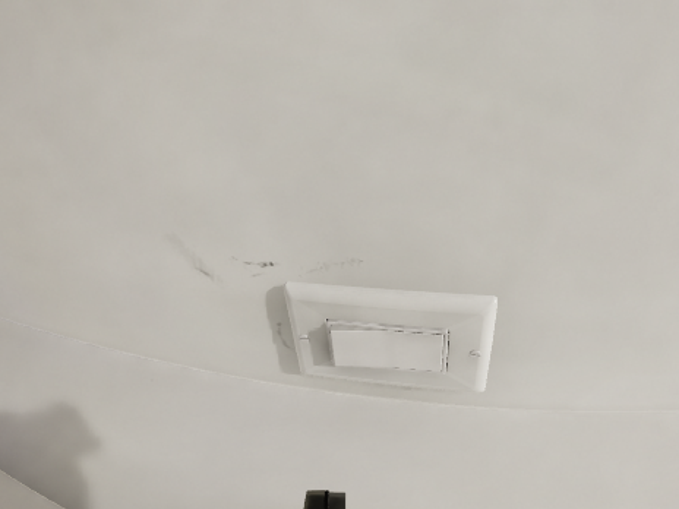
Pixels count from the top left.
The segment joining pixel (621, 438) and the rocker light switch at (388, 353) has a length of 0.156 metres.
The camera depth at pixel (565, 12) is 0.150 metres.
The depth of the rocker light switch at (388, 353) is 0.254 metres.
Between pixel (312, 385) and pixel (117, 204), the one closer to the camera is pixel (117, 204).
The distance from the camera to pixel (104, 98) is 0.224 metres.
distance from pixel (16, 211) to pixel (312, 385) is roughly 0.256 metres
As far as I can tell, pixel (324, 53) is 0.185 metres from the camera.
